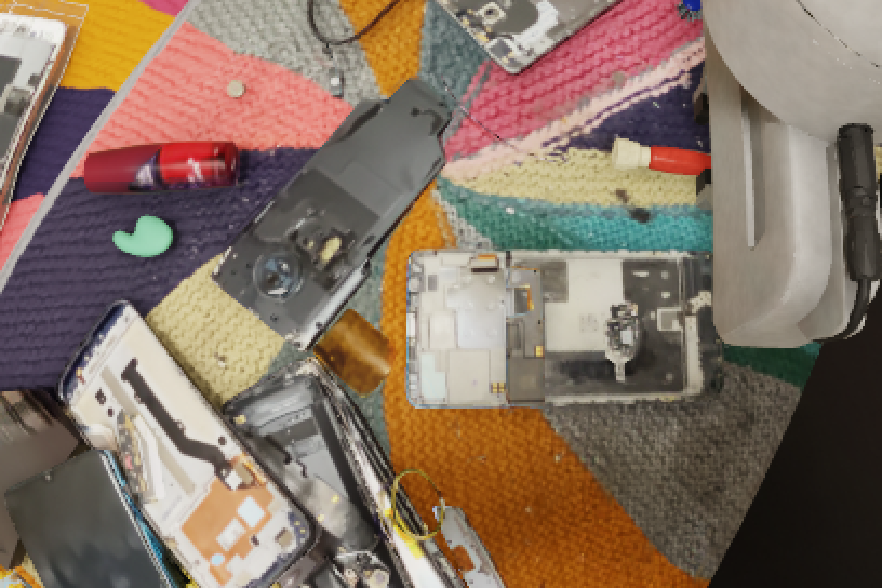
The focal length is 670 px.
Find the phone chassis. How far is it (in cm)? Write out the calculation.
Pixel: (675, 316)
Edges: (565, 249), (565, 406)
Size in the image = 406 - 249 = 157 px
Actual size ≈ 7.5 cm
Distance = focal length * actual size / size in the image = 670 * 7.5 / 157 = 32.0 cm
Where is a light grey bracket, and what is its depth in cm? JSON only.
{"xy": [476, 563], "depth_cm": 29.8}
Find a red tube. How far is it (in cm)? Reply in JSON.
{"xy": [197, 174], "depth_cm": 30.4}
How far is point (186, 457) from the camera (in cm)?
29.4
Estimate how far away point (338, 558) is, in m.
0.287
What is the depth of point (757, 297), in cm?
20.2
